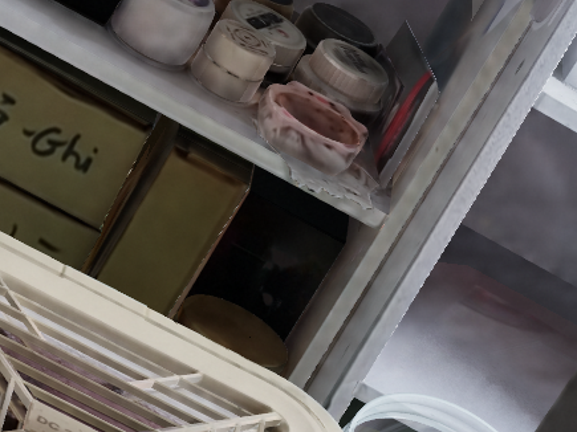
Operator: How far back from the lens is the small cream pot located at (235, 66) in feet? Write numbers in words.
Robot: Four feet.
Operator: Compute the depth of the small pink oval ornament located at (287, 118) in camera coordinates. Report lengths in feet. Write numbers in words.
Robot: Four feet.
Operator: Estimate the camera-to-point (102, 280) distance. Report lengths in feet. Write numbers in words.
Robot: Four feet.
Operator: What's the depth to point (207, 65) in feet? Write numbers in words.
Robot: Four feet.
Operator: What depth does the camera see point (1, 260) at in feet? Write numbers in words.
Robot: Four feet.
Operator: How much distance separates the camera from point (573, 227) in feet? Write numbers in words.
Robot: Five feet.
